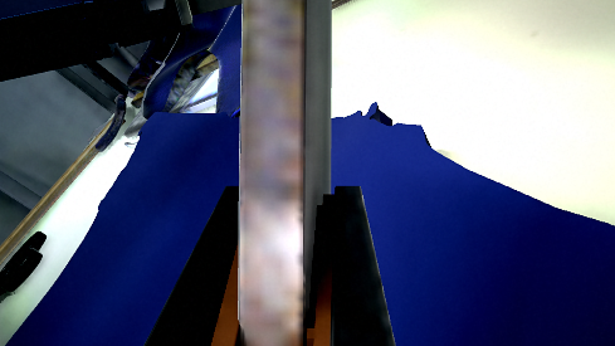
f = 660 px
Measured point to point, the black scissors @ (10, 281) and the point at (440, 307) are 67 centimeters apart.
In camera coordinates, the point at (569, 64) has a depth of 35 centimeters.
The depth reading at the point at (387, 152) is 37 centimeters.
